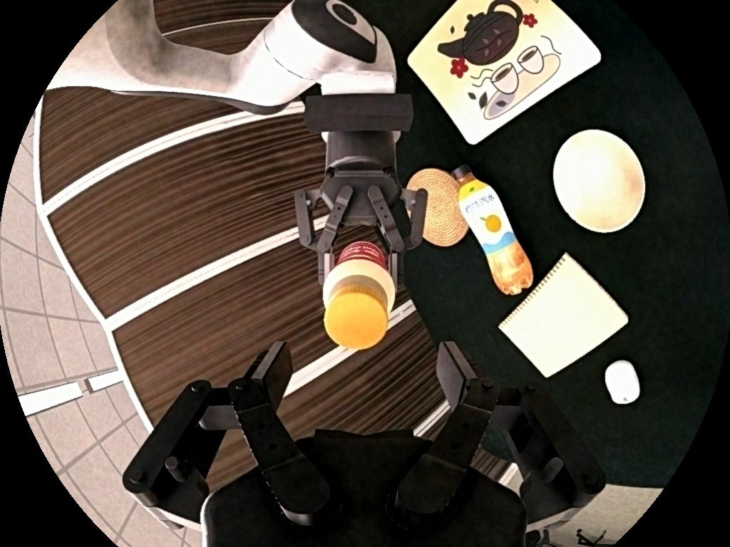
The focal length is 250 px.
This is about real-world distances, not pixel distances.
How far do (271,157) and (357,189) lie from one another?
824 mm

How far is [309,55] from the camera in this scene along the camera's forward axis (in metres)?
0.172

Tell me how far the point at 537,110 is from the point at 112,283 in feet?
4.253

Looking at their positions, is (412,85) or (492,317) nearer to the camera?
(412,85)

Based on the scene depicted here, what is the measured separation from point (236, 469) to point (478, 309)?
1.033 meters

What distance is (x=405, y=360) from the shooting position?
1.113 m

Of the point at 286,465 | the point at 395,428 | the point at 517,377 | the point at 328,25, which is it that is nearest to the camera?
the point at 286,465

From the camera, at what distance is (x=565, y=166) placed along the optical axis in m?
0.229

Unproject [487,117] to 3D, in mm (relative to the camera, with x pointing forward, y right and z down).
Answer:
(300, 184, -235)

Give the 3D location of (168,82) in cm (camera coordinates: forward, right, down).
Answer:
(14.0, -18.8, -18.3)

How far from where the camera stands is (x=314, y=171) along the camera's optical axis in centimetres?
103.6

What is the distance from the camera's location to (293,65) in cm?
18.3

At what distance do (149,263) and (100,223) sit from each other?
262mm

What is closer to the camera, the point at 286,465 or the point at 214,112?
the point at 286,465

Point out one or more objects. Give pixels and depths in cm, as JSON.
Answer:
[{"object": "round bowl", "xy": [607, 168], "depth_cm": 19.2}, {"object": "notebook", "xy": [564, 321], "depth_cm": 32.5}, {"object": "white mouse", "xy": [617, 372], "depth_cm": 23.8}, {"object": "orange drink bottle", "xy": [492, 228], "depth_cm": 33.2}]

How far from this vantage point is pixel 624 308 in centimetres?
23.3

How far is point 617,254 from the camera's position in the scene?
226mm

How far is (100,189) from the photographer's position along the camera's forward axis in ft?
1.587
